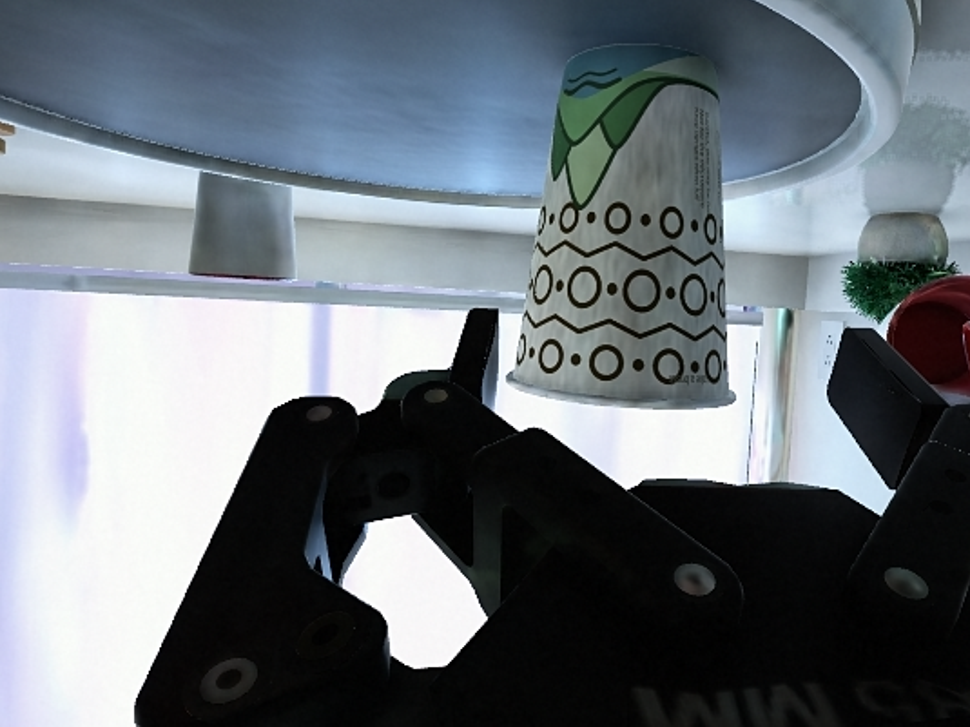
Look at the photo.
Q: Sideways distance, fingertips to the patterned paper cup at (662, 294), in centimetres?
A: right: 0.8 cm
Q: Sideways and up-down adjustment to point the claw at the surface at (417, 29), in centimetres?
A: left: 7.3 cm, up: 7.1 cm
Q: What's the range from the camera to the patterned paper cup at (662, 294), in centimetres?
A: 21.4 cm
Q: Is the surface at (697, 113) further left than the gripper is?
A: no
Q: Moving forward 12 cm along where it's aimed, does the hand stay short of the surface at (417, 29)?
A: no
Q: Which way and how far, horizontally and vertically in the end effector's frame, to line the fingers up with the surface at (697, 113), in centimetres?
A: right: 2.2 cm, up: 4.6 cm
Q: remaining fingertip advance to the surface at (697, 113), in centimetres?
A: 7.7 cm
